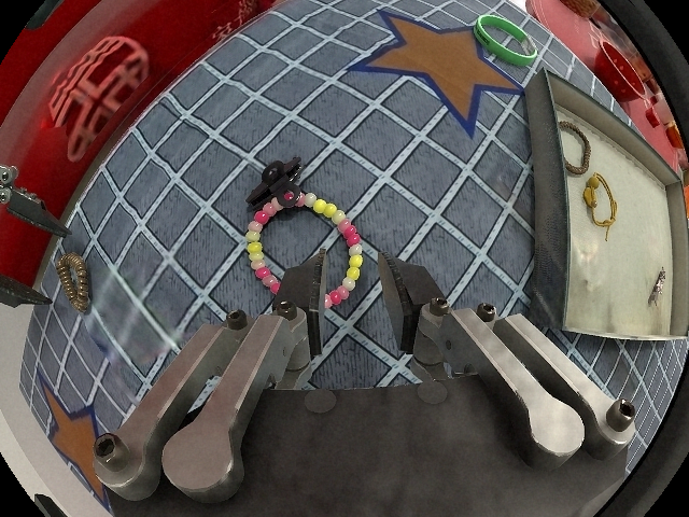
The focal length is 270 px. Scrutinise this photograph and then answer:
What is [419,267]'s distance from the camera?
0.327ft

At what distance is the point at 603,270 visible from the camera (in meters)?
0.156

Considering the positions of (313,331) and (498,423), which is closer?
(498,423)

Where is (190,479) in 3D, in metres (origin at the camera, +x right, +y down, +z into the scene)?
(-0.019, 0.028, 0.022)

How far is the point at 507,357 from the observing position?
1.67 inches

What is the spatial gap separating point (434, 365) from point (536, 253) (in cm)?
14.0

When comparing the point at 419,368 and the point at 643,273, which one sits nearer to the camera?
the point at 419,368

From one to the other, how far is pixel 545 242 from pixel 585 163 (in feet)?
0.344

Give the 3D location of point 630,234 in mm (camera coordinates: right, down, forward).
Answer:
(279, -24, 159)

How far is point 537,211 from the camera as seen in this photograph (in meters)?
0.160

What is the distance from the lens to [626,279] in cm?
15.6

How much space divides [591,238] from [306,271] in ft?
0.740

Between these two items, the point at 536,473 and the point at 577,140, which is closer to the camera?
the point at 536,473

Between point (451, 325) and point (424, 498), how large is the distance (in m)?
0.039

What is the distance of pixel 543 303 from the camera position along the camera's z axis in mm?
141

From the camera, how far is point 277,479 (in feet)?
0.095

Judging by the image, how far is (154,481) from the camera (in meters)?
0.023
